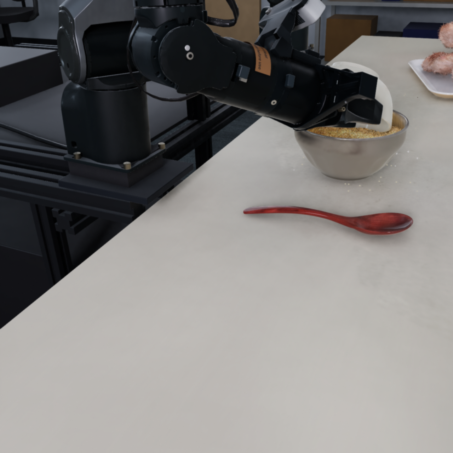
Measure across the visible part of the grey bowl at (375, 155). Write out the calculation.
Physical size: about 11.6 cm
Opposite edges: (307, 159), (405, 138)
Size in the image = sqrt((405 - 307)^2 + (159 - 138)^2) = 100 px
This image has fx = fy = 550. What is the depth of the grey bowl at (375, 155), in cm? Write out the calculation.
Depth = focal length * physical size / size in the image = 550 * 11.6 / 100 = 63.8 cm
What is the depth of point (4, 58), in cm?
107.6
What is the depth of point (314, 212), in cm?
57.5
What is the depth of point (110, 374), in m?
0.399
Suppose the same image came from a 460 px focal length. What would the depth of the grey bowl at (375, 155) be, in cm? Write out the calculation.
Depth = focal length * physical size / size in the image = 460 * 11.6 / 100 = 53.4 cm
